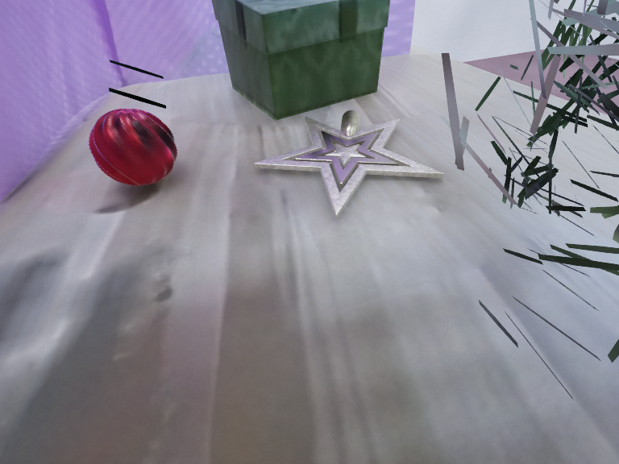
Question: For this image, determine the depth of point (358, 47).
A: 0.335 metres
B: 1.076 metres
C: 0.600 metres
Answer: A: 0.335 metres

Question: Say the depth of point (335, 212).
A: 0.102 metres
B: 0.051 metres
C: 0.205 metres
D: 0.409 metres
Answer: C: 0.205 metres

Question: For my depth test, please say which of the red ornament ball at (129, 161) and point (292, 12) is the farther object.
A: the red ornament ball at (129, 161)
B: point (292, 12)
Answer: B: point (292, 12)

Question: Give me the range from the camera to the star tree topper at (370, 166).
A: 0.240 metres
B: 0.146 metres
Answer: A: 0.240 metres

